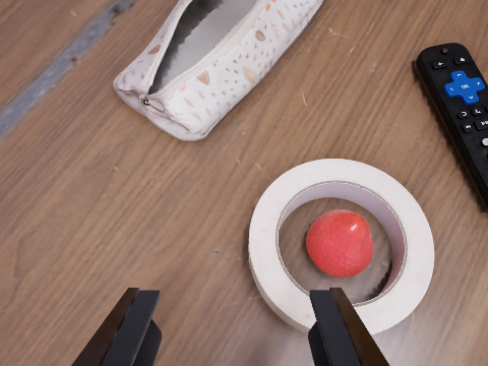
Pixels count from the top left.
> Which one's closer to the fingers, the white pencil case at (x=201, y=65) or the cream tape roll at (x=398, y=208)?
the cream tape roll
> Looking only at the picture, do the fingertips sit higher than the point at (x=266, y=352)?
yes
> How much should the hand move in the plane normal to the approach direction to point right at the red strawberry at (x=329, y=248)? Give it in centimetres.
right: 5.4 centimeters / down: 1.0 centimeters
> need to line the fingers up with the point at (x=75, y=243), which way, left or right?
left
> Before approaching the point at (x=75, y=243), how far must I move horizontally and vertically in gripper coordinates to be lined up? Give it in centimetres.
left: 11.0 centimeters / down: 2.0 centimeters
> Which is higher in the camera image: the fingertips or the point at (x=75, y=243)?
the point at (x=75, y=243)
